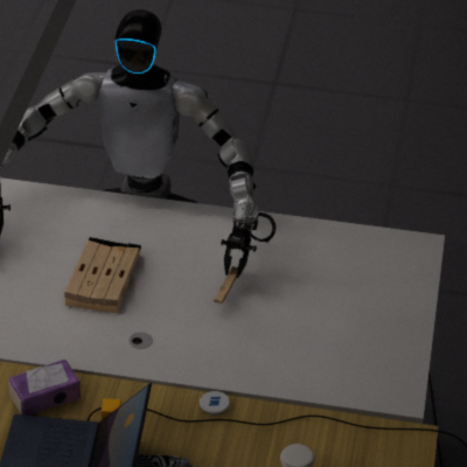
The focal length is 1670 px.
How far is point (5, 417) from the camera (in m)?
3.96
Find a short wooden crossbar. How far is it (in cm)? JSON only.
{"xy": [228, 284], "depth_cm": 427.6}
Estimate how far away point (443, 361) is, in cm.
522.6
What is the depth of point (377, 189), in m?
5.86
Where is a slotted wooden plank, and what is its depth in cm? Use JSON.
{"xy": [107, 246], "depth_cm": 438.5}
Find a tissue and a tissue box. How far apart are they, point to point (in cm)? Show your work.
Tissue: pixel (43, 376), depth ≈ 396.7 cm
Tissue box: pixel (23, 403), depth ≈ 392.2 cm
Gap in the image plane ≈ 7.2 cm
Depth gap = 396.7 - 392.2 = 4.5 cm
Straight-line distance = √(gap in the image plane² + depth gap²) = √(7.2² + 4.5²) = 8.5 cm
